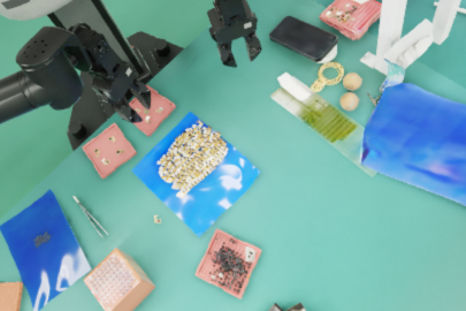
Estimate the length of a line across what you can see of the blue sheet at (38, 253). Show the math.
True size ~ 14.7 cm
Edge pixels: (16, 264), (74, 236)
Apparent size = sqrt((74 - 16)**2 + (264 - 236)**2) = 64 px
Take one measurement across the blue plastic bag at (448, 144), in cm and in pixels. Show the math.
True size ~ 19.0 cm
Edge pixels: (433, 192), (461, 103)
Apparent size = sqrt((461 - 433)**2 + (192 - 103)**2) = 93 px
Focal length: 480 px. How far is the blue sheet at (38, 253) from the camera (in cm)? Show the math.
Depth = focal length * true size / apparent size = 480 * 14.7 / 64 = 110.2 cm
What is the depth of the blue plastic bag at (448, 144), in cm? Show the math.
Depth = focal length * true size / apparent size = 480 * 19.0 / 93 = 98.1 cm
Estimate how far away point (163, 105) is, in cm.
115.1
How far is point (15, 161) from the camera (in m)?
2.10
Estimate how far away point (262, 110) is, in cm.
108.4
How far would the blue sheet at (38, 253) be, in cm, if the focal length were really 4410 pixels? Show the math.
Depth = focal length * true size / apparent size = 4410 * 14.7 / 64 = 1012.9 cm
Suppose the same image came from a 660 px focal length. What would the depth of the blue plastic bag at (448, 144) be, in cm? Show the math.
Depth = focal length * true size / apparent size = 660 * 19.0 / 93 = 134.8 cm
